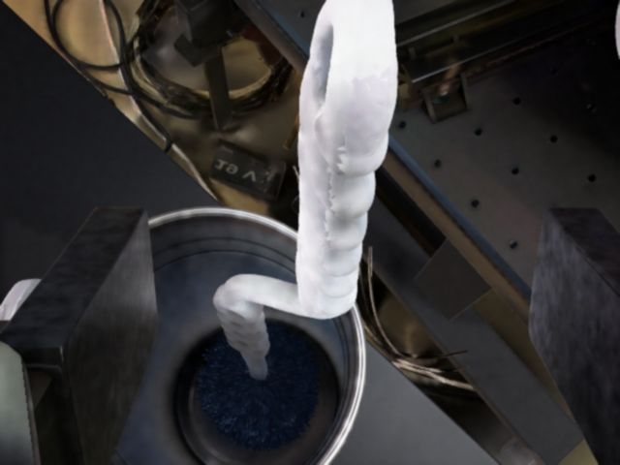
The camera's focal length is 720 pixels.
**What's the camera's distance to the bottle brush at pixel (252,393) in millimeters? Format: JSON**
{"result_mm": 330}

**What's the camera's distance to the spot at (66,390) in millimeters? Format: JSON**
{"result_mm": 70}

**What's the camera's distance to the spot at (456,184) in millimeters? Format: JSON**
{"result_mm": 402}

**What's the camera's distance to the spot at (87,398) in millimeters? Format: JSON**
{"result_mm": 75}

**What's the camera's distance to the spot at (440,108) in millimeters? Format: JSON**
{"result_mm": 414}

